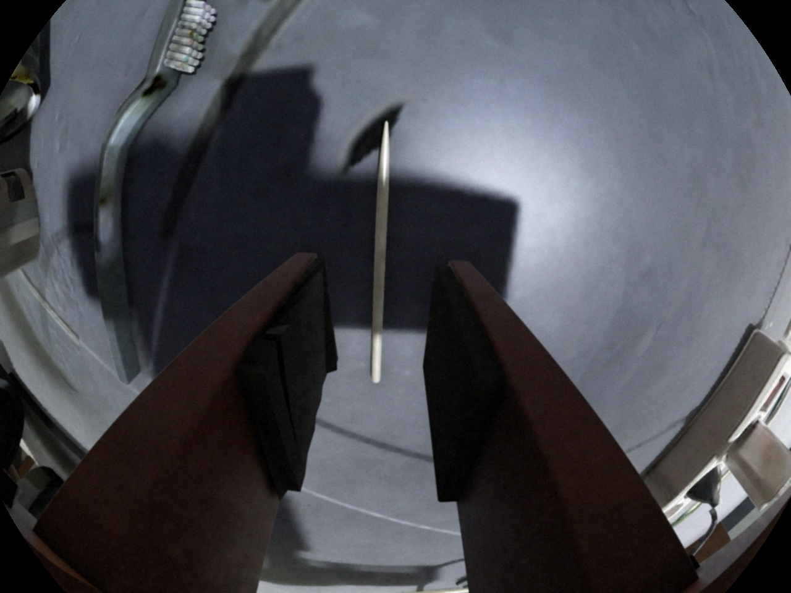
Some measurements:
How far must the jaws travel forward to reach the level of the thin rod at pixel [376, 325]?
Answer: Around 2.3 centimeters
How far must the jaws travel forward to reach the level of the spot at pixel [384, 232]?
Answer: Around 2.4 centimeters
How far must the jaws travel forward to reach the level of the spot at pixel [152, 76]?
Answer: Around 1.6 centimeters
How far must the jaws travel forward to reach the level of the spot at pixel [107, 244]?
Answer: Around 1.9 centimeters
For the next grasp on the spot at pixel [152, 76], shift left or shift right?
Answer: Left
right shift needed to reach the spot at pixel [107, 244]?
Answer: No
